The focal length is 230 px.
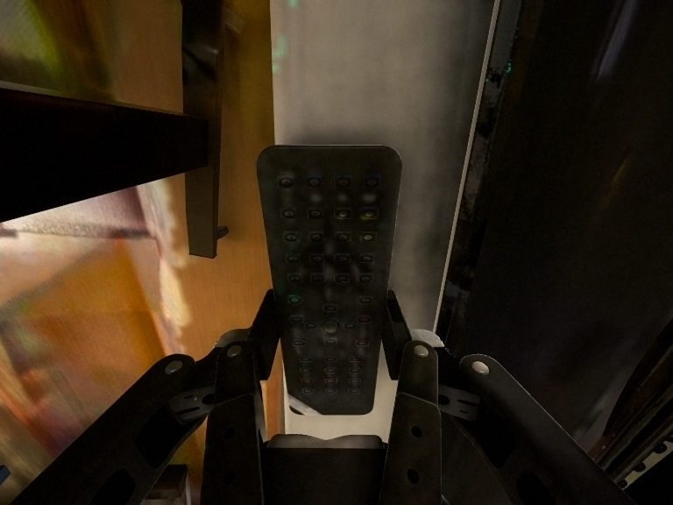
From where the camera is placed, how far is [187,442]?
1290mm

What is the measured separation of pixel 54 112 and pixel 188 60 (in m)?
0.367

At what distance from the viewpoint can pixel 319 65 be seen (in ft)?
0.300

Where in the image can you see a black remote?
(343,214)

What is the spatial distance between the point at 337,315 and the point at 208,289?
0.892 metres

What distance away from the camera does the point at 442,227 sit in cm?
12.5

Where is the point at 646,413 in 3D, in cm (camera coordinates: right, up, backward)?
(8.8, -4.6, -6.6)

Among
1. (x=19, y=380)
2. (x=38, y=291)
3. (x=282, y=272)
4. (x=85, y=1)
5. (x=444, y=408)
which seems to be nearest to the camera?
(x=444, y=408)

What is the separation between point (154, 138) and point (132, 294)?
2.472ft

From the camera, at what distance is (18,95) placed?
0.622ft

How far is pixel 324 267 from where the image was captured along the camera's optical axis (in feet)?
0.341

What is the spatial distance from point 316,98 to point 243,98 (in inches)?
25.99

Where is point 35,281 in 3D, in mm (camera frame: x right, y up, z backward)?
(-1043, -102, -806)

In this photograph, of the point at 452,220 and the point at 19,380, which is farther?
the point at 19,380

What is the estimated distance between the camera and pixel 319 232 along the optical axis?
9.6 centimetres

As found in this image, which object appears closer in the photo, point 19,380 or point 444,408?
point 444,408

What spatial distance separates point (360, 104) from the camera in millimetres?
98

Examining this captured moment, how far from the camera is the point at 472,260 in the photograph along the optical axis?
93 millimetres
